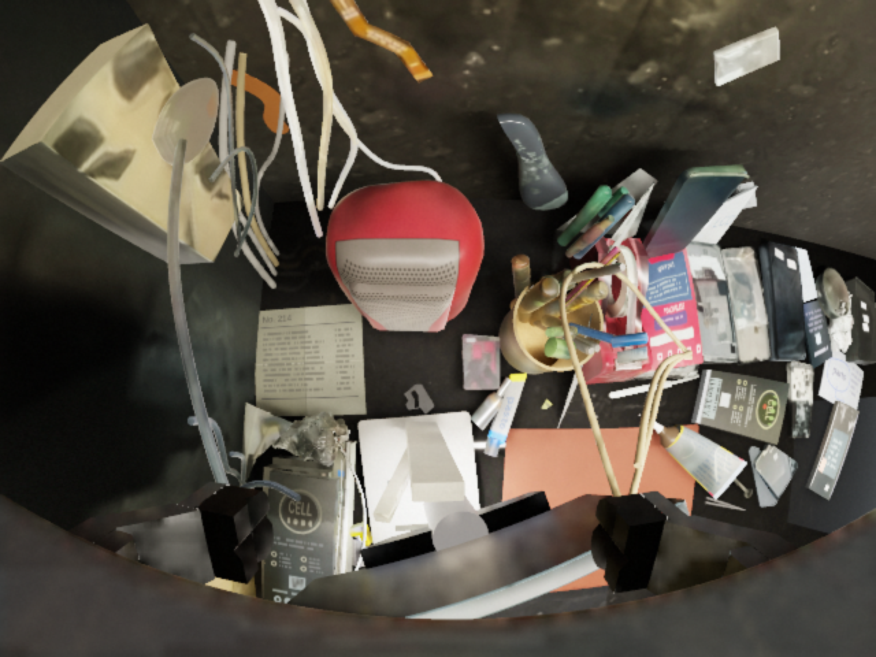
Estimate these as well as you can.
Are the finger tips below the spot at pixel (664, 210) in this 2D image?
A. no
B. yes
B.
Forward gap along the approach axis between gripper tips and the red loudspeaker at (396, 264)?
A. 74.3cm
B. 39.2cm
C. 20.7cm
C.
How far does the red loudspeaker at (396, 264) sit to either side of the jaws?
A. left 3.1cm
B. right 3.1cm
A.
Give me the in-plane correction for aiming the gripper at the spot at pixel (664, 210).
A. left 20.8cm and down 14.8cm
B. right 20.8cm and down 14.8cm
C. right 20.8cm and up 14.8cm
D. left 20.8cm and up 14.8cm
C.
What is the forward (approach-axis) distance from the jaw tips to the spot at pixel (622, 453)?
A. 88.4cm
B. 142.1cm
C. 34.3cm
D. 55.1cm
C.
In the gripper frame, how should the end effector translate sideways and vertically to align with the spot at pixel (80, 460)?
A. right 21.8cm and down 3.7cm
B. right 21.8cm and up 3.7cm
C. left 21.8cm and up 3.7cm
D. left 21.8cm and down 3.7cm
D.
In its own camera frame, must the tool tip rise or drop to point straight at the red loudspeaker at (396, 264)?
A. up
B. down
A.
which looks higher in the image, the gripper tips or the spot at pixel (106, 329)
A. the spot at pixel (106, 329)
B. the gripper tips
A.
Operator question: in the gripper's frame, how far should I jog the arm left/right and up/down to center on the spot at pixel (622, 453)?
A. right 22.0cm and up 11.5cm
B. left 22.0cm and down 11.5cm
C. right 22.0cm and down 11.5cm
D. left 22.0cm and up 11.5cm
C.
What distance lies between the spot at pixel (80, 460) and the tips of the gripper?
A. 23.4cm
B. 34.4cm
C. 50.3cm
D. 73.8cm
A.
